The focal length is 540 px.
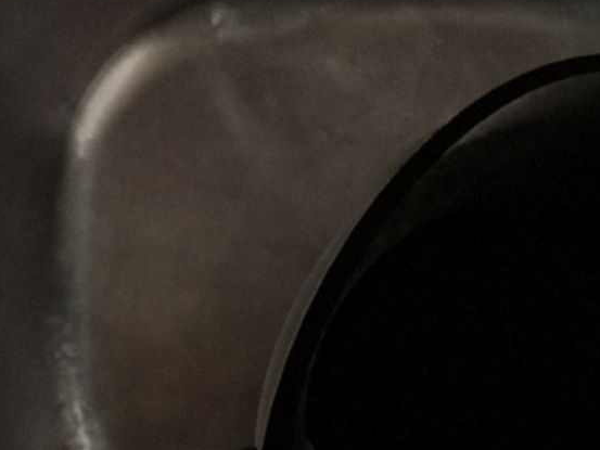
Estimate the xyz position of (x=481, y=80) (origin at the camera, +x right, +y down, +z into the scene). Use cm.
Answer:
(8.5, -6.6, 23.7)

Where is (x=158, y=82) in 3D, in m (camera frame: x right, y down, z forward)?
(-0.059, -0.058, 0.214)

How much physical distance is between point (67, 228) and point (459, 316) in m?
0.15

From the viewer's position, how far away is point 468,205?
196 millimetres

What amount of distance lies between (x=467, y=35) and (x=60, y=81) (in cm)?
18.3

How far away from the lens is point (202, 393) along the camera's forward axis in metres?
0.21

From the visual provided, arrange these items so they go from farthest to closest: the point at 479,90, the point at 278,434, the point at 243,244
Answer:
the point at 479,90
the point at 243,244
the point at 278,434

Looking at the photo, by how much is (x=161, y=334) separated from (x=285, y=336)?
10.2 centimetres

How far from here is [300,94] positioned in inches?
8.81

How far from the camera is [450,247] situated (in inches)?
7.79

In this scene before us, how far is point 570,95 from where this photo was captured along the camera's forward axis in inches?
5.17

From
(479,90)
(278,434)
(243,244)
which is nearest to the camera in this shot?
(278,434)

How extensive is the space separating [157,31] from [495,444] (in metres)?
0.22

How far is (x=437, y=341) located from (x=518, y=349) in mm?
36

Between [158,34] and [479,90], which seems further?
[479,90]

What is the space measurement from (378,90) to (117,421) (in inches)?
6.95

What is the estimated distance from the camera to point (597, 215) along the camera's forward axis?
0.19 meters

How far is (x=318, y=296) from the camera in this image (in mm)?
97

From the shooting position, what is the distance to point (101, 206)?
0.675 feet

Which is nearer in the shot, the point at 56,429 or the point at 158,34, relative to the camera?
the point at 56,429

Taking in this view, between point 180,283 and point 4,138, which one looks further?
point 180,283

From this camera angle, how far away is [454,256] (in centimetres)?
19.8

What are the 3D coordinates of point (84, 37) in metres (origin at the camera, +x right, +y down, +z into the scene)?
(-0.084, -0.069, 0.187)
